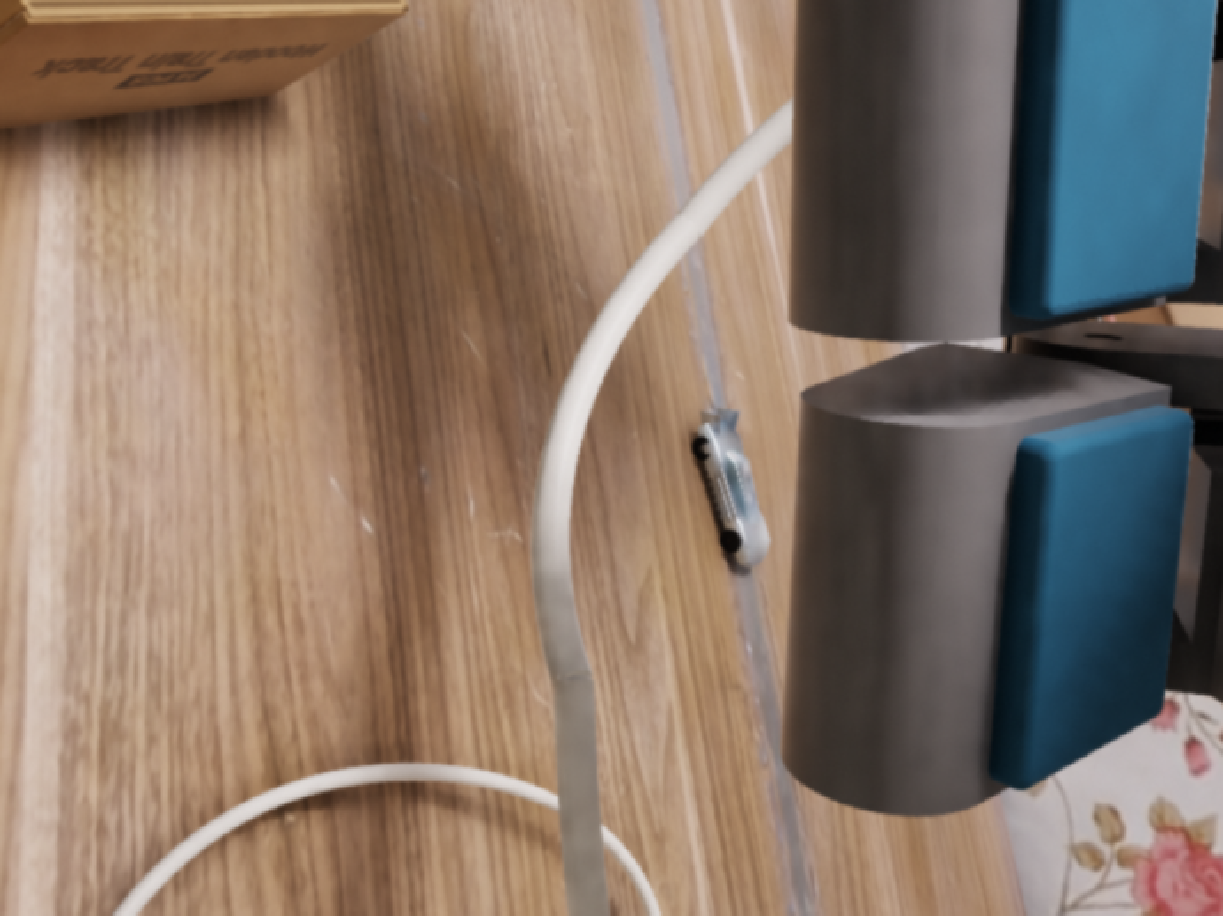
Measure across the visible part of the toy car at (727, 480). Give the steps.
Physical size ≈ 7.2 cm
Edges: (711, 413), (748, 566)
Apparent size = √((748 − 711)² + (566 − 413)²) = 157 px
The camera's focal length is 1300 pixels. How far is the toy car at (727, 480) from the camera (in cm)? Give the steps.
Depth = focal length × physical size ÷ apparent size = 1300 × 7.2 ÷ 157 = 59.6 cm
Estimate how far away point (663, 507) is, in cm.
57.0
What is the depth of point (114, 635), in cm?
33.4
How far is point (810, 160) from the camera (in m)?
0.08
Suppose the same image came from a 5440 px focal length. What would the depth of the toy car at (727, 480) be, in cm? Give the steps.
Depth = focal length × physical size ÷ apparent size = 5440 × 7.2 ÷ 157 = 249.5 cm
